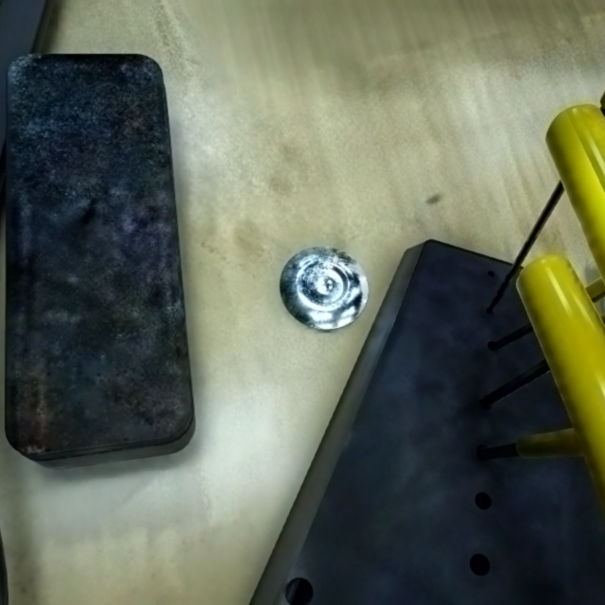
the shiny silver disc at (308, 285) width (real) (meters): 0.031
